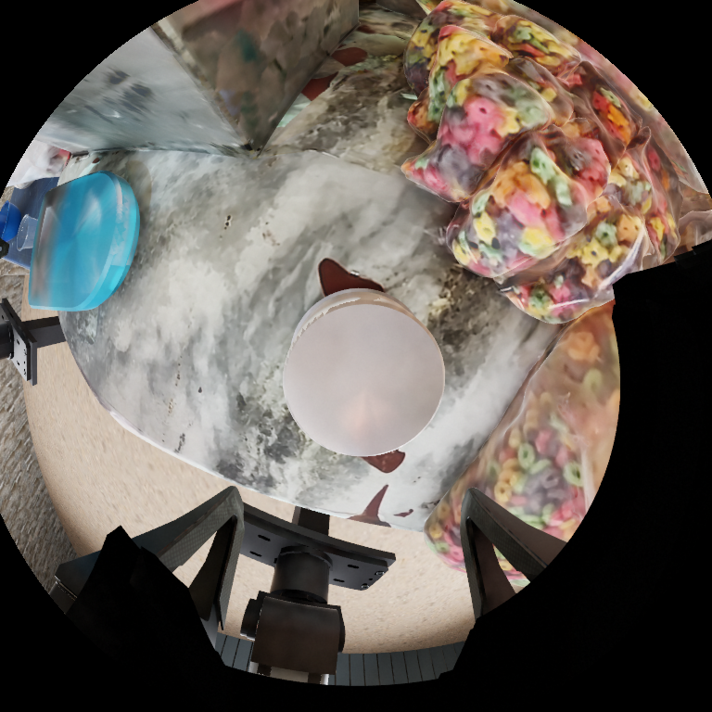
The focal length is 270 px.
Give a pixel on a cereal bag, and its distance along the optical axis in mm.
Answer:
(540,168), 89 mm

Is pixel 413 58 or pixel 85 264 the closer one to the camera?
pixel 413 58

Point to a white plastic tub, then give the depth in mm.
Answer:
[348, 357], 138 mm

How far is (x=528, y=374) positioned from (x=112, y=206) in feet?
1.339

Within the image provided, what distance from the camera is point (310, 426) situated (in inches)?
5.70

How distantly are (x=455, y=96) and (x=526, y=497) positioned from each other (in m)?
0.260

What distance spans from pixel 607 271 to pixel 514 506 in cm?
18.1

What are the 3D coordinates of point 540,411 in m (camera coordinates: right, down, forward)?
(0.133, 0.040, 0.159)

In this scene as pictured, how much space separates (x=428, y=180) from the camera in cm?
16.1

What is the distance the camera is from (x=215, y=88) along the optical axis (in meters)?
0.082

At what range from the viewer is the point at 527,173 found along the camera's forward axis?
0.308 feet

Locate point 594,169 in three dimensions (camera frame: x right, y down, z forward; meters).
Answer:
(0.146, -0.114, 0.088)

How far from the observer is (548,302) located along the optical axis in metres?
0.168

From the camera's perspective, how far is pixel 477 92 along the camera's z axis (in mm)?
79

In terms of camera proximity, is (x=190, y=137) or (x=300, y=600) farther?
(x=300, y=600)

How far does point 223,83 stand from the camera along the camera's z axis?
84 millimetres

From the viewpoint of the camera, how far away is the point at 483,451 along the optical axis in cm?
22.3

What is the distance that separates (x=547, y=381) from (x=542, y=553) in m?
0.148

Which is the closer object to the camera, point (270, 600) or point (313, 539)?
point (270, 600)
